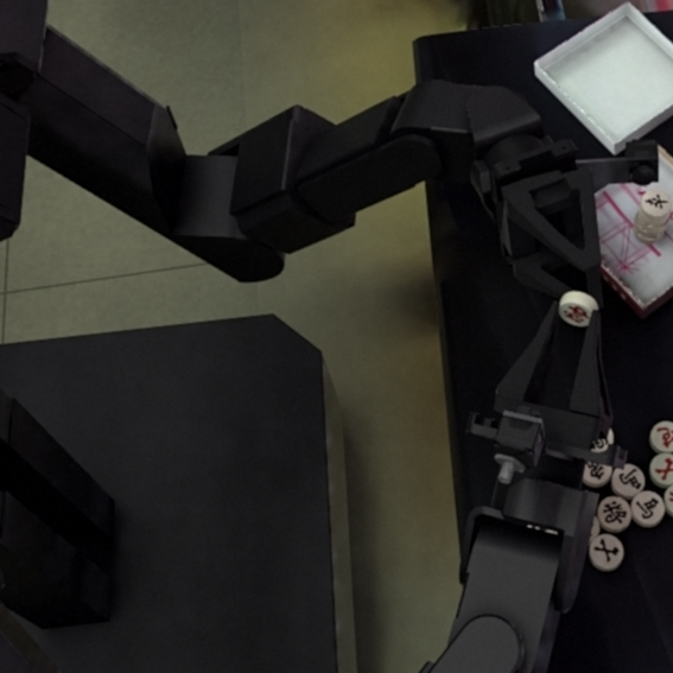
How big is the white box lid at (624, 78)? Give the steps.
True size ≈ 12.4 cm
Endpoints: (578, 33), (665, 119)
Size in the image = √((665 - 578)² + (119 - 33)²) = 122 px
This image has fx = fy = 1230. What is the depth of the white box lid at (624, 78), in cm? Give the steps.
Depth = focal length × true size / size in the image = 1230 × 12.4 / 122 = 125.0 cm
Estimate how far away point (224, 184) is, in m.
1.136
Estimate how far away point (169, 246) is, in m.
1.975
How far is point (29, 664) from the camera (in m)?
0.706
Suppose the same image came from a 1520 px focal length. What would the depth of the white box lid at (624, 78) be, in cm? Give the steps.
Depth = focal length × true size / size in the image = 1520 × 12.4 / 122 = 154.5 cm
